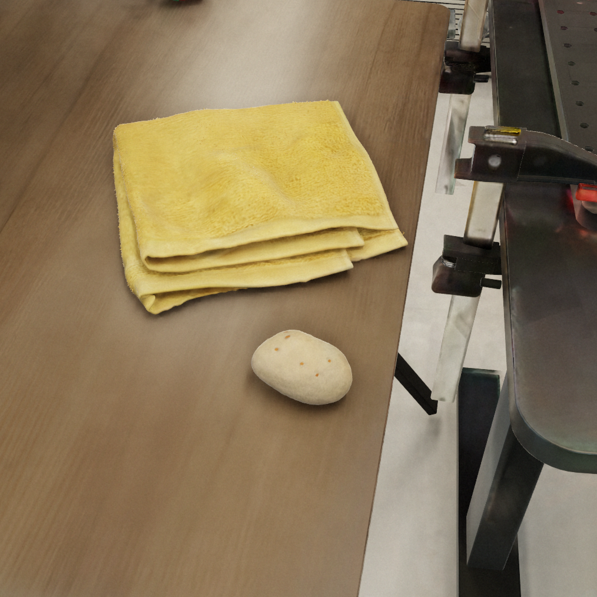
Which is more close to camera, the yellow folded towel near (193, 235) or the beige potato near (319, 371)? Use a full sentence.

In the depth comparison of the yellow folded towel near (193, 235) and the beige potato near (319, 371), the closer one is the beige potato.

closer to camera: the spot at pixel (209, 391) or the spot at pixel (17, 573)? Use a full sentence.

Looking at the spot at pixel (209, 391) and the spot at pixel (17, 573), the camera sits closer to the spot at pixel (17, 573).

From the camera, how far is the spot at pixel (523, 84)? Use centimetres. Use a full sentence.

The spot at pixel (523, 84) has a depth from the camera of 56.2 cm.

